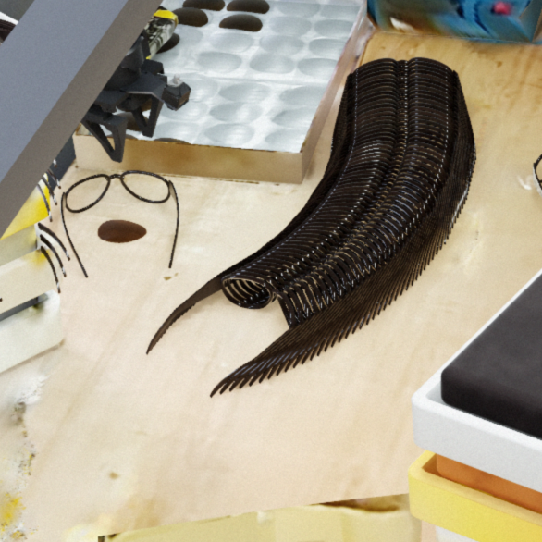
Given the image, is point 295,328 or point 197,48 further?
point 197,48

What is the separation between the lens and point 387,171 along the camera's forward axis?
3833 mm

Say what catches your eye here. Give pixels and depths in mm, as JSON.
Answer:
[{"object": "brown cardboard tray box", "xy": [139, 154], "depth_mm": 3918}]

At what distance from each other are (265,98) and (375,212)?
0.34 m

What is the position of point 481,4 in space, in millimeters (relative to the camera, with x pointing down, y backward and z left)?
(-350, -4100, -276)

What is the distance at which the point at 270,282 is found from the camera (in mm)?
3649

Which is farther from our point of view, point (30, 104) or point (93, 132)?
point (93, 132)

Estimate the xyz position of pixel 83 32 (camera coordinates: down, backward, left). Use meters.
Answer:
(-0.153, -2.009, 0.120)

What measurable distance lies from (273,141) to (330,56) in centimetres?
21.2

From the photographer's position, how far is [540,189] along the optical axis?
3798 millimetres

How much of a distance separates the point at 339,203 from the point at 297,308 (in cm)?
21.5

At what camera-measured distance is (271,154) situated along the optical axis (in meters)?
3.87

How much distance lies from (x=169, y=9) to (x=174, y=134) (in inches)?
12.25

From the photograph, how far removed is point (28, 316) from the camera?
11.755 feet

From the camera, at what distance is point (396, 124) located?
3.92 metres

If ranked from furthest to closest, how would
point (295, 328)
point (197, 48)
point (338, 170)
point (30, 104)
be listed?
point (197, 48)
point (338, 170)
point (295, 328)
point (30, 104)

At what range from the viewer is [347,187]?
3.79 meters

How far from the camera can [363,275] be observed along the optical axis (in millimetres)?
3657
